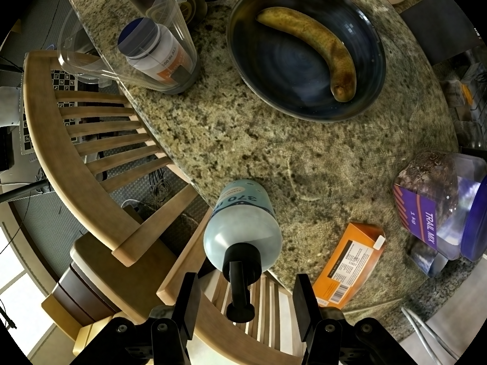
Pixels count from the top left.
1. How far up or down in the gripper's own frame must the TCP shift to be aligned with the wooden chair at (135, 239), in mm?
47 millimeters down
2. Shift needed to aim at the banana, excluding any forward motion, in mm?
94 millimeters right, then 207 millimeters up
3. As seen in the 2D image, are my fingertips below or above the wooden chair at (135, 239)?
below
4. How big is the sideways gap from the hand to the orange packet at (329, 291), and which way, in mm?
147 millimeters right
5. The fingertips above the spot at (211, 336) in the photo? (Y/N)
Y
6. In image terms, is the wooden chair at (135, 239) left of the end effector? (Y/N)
Y
